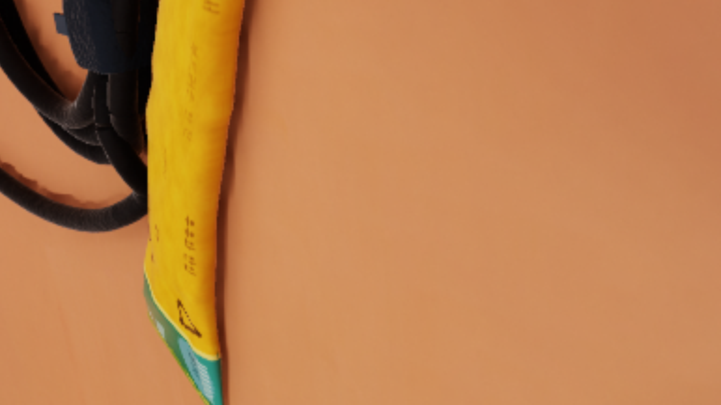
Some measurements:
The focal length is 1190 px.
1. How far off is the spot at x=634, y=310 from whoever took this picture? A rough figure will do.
about 13 centimetres
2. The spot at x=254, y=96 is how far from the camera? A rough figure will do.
about 18 centimetres
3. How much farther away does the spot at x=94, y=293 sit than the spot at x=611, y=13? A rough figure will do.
about 15 centimetres
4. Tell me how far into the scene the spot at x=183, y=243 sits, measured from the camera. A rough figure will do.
about 20 centimetres
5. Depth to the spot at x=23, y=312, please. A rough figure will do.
about 31 centimetres
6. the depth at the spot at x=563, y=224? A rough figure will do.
about 13 centimetres
